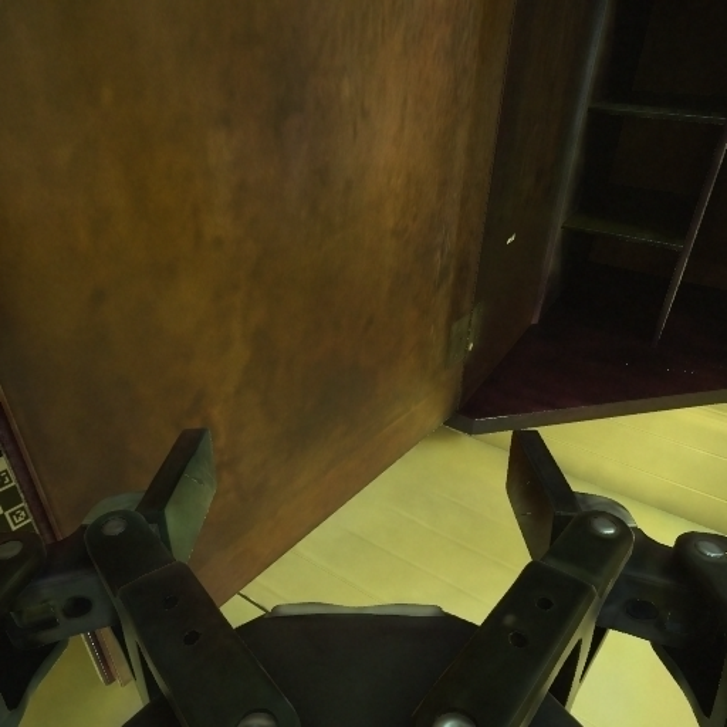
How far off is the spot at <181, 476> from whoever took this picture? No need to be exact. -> 5 inches
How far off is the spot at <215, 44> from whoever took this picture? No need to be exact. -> 8 inches
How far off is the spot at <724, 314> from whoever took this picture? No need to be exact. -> 28 inches
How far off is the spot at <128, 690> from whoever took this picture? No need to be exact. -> 28 inches
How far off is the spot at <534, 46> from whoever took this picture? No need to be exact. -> 15 inches
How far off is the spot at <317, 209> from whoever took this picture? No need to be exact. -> 11 inches
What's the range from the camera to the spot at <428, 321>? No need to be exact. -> 16 inches
